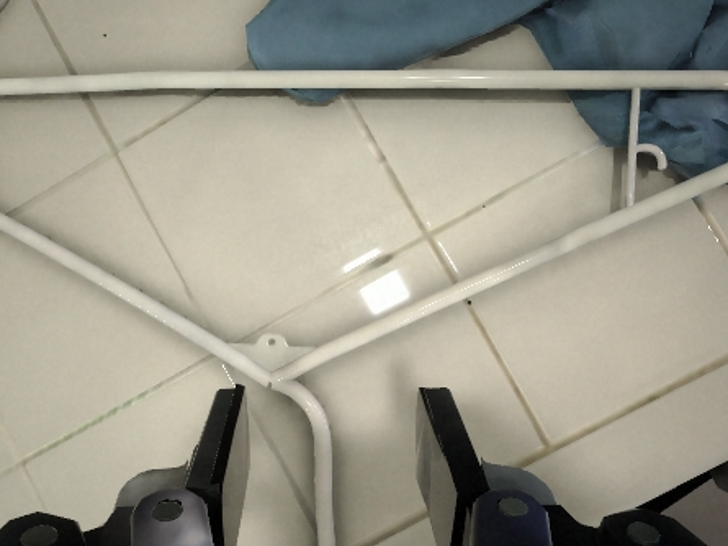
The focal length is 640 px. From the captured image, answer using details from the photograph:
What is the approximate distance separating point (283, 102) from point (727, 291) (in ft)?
0.716

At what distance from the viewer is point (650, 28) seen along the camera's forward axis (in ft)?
0.900

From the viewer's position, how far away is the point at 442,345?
0.980 ft

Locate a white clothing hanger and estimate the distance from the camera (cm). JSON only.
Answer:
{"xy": [259, 365], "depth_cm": 29.0}

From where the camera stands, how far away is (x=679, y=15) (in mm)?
270

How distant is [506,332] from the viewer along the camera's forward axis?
0.299 meters

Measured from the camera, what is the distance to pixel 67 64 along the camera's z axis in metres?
0.308

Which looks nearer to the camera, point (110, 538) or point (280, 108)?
point (110, 538)

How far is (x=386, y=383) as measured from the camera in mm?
298

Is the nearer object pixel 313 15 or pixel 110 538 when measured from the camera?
pixel 110 538

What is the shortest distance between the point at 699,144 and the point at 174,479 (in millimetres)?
248

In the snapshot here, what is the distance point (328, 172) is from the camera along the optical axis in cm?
30.3

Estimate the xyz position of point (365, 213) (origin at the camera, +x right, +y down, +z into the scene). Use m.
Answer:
(0.000, -0.028, 0.302)

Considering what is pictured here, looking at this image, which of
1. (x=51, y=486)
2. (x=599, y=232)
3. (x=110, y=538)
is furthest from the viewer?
(x=51, y=486)

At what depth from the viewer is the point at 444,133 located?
0.993 feet

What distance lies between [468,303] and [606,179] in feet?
0.274

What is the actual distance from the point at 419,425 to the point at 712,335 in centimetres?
20.8

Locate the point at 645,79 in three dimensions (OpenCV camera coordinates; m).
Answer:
(0.116, -0.080, 0.276)
